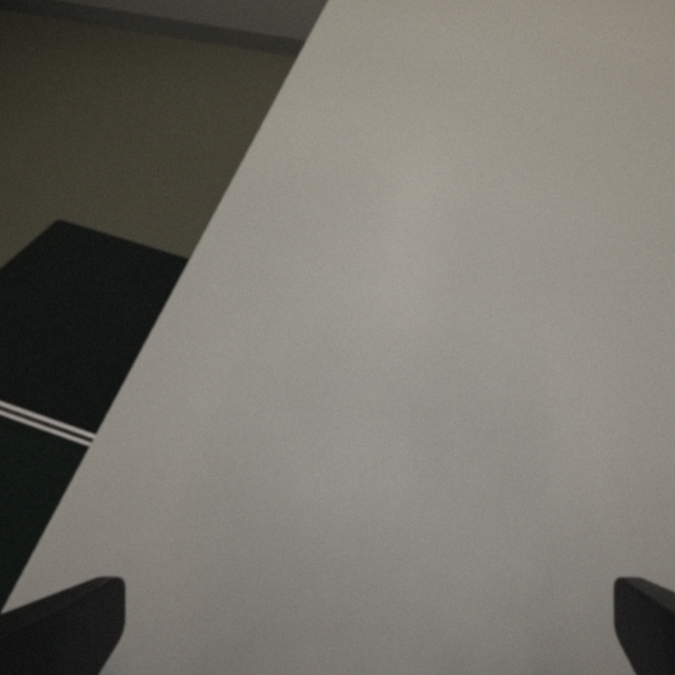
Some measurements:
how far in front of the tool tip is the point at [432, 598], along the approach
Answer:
5 in
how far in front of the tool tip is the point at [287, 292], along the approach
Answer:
9 in
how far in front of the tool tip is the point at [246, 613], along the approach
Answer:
5 in
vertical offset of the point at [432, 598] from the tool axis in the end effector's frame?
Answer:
3 in down
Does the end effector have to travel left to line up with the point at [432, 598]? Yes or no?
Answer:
no
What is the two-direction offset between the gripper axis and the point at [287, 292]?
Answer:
3 in left; 3 in up
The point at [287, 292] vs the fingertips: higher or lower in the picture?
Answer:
higher
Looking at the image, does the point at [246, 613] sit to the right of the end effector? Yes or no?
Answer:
no
